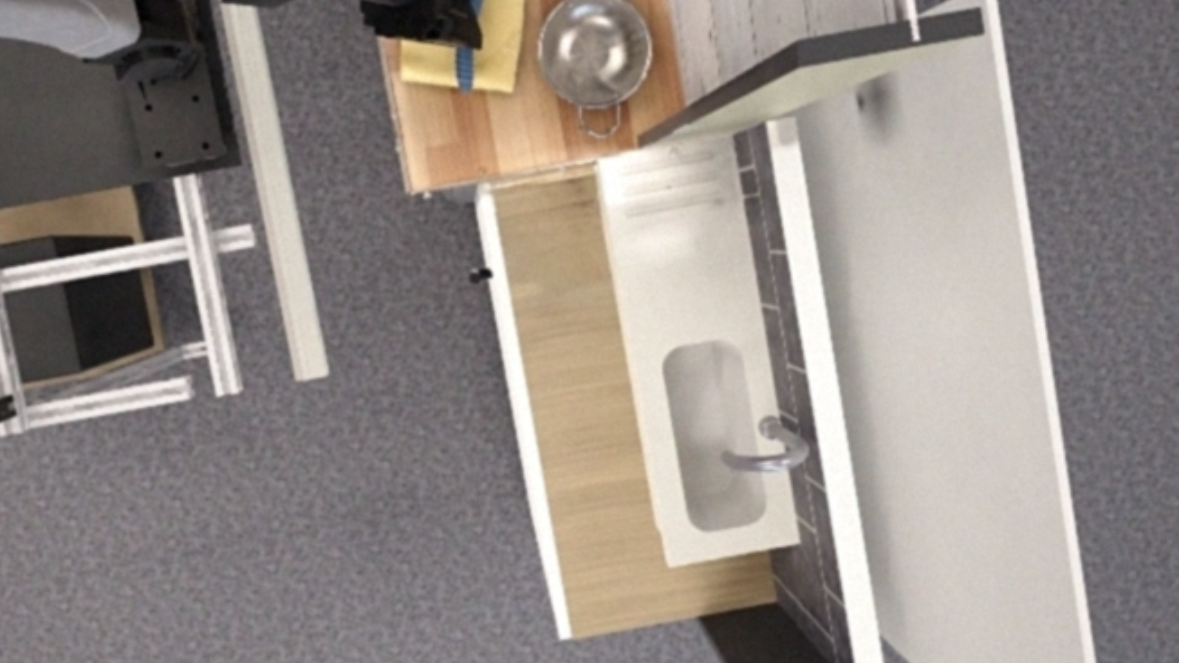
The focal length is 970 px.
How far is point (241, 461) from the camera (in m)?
1.460
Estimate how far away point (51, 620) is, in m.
1.468
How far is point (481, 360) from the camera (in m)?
1.459
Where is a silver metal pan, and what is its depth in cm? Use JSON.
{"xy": [600, 53], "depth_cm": 84.1}
